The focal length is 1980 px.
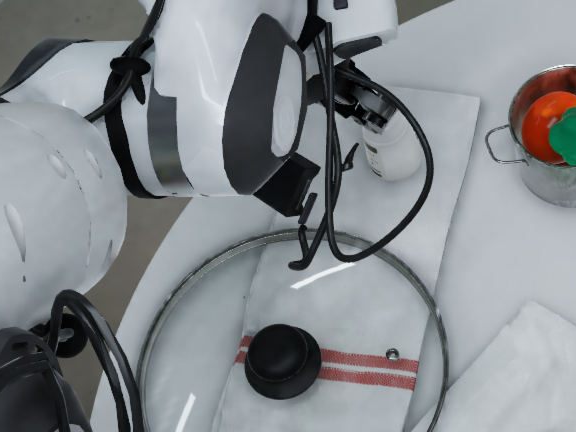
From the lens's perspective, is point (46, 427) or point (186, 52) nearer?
point (46, 427)

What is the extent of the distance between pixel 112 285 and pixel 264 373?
38.16 inches

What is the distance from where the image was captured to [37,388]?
0.849m

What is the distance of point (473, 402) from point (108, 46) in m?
0.432

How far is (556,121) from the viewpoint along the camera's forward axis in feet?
4.989

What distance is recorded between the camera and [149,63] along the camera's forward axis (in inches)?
46.78

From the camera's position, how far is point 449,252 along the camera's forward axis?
1.547 m

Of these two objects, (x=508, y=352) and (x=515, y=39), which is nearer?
(x=508, y=352)

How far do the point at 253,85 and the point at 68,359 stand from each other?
125.4 cm

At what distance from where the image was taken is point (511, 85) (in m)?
1.609

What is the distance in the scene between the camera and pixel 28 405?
839 mm

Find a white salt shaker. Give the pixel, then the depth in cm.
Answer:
[391,156], 155.1 cm

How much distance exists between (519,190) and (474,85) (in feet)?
0.350

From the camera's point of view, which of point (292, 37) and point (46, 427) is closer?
point (46, 427)

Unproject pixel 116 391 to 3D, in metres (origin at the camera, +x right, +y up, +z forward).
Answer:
(-0.077, -0.079, 0.884)

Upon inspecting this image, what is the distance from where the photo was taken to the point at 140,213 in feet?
8.046

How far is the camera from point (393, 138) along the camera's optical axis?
1.535 meters

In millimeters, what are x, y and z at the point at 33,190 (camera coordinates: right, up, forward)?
(-119, 12, 924)
